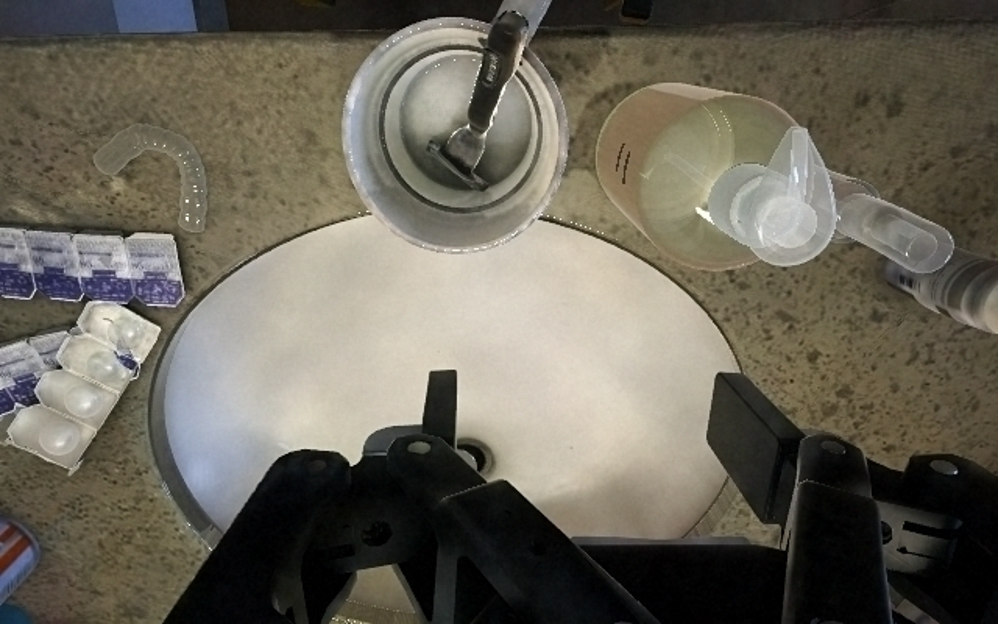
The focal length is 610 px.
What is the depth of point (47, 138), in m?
0.35
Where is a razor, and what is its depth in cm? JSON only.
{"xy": [463, 159], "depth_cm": 31.4}
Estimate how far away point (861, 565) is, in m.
0.09
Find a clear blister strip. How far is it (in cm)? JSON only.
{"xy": [83, 379], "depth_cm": 40.0}
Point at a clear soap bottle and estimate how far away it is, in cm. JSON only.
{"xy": [685, 142], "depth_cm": 23.4}
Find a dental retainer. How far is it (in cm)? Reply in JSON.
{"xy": [109, 152], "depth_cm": 35.0}
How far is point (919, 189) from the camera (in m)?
0.36
